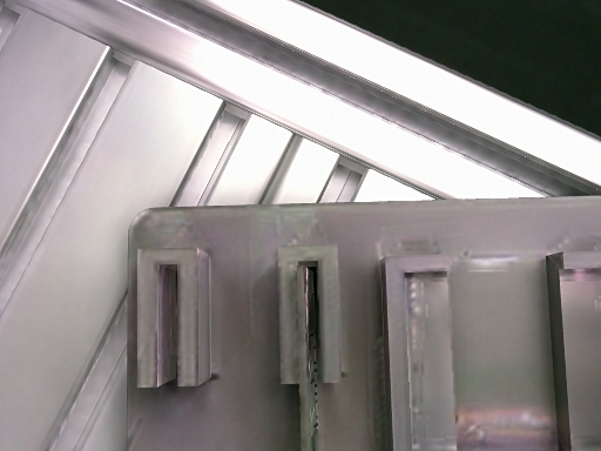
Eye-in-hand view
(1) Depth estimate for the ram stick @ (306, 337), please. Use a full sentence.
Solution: Along the camera's viewing axis, the ram stick @ (306, 337) is 17.1cm out.
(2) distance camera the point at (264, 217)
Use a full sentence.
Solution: Along the camera's viewing axis, the point at (264, 217) is 19.9cm out.
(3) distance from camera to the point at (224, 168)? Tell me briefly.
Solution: The point at (224, 168) sits 20.9cm from the camera.
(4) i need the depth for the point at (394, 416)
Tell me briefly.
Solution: The point at (394, 416) appears at a camera distance of 17.9cm.
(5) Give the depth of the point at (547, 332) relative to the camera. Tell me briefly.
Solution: The point at (547, 332) is at a depth of 19.4cm.
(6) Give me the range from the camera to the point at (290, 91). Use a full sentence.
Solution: The camera sees the point at (290, 91) at a depth of 21.1cm.
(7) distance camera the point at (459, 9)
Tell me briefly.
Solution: The depth at the point at (459, 9) is 108.2cm.
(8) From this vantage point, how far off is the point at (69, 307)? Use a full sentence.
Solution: From the viewpoint of this photo, the point at (69, 307) is 20.4cm away.
